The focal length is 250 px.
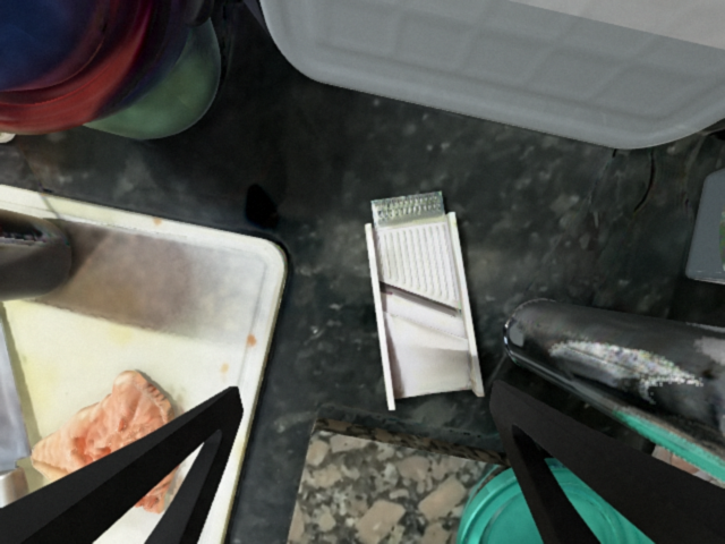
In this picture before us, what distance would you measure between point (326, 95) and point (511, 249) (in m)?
0.24

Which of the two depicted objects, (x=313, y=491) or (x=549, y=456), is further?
(x=549, y=456)

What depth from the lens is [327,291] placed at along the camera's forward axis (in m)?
0.25

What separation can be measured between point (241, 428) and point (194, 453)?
0.05 meters

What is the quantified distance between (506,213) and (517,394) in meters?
0.22

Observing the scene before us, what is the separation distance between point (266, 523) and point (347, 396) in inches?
5.80

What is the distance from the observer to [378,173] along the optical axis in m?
0.25

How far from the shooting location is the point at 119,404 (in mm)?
222

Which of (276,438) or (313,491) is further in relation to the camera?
(276,438)

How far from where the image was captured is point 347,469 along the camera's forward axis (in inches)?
8.98

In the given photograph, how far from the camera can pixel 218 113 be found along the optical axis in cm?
24.8

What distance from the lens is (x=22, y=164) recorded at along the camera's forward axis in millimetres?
245

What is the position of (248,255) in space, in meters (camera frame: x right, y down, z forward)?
(-0.109, -0.016, 0.243)

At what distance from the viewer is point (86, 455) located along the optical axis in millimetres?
224

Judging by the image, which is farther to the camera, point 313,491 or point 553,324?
point 313,491

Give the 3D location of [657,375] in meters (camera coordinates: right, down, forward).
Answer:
(0.142, 0.050, 0.122)

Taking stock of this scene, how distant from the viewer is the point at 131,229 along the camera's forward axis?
0.792 ft
